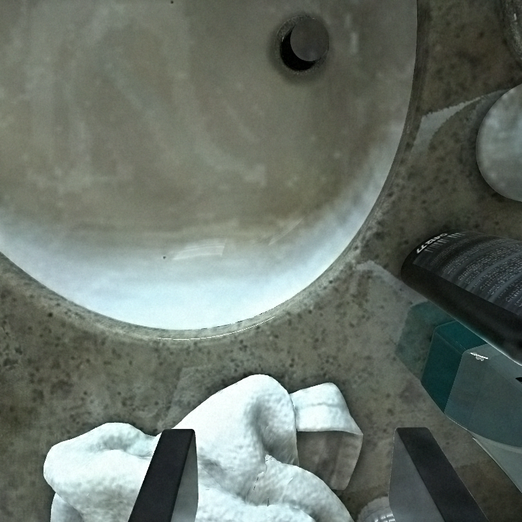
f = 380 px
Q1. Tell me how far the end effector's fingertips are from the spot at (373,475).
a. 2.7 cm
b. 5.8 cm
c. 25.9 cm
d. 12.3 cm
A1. c. 25.9 cm

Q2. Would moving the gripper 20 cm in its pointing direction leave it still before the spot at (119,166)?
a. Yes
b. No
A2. a. Yes

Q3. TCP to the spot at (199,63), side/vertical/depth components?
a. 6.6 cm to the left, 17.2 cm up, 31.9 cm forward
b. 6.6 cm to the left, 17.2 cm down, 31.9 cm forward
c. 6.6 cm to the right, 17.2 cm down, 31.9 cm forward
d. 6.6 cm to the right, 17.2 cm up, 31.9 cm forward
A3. a. 6.6 cm to the left, 17.2 cm up, 31.9 cm forward

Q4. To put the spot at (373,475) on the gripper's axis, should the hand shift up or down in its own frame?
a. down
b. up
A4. a. down

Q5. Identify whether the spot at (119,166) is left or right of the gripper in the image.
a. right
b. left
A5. b. left

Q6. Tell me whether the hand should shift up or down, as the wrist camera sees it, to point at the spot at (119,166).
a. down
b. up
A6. b. up

